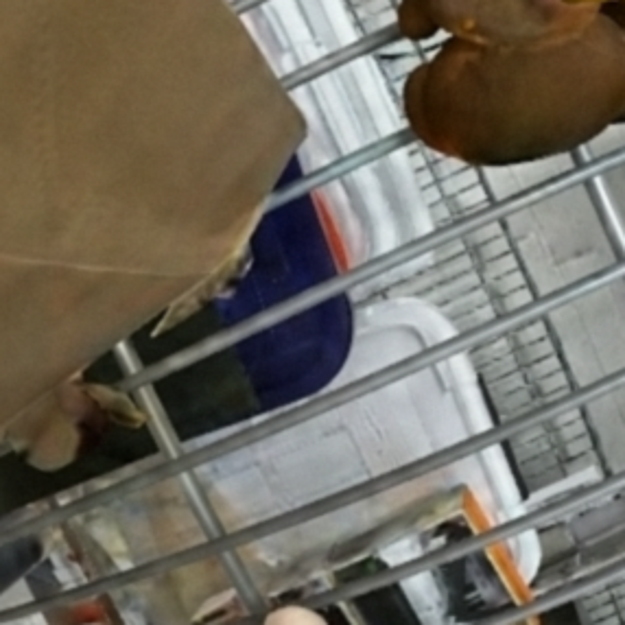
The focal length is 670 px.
(1) What's the distance from my viewpoint to the surface at <219, 608>, in cm? Roughly is fine.
Solution: Approximately 53cm
(2) Farther one, the surface at <51, 204> or the surface at <186, 411>?
Solution: The surface at <186, 411>
(3) The surface at <60, 374> is how far from the surface at <219, 608>, in cm? Roughly is fine.
Solution: Approximately 47cm
(4) From the camera's point of view, is the surface at <514, 86> or the surface at <219, 444> farther away?
Solution: The surface at <219, 444>
(5) What's the range from the camera to the surface at <60, 374>, in cm? Roughly is fine.
Solution: Approximately 13cm
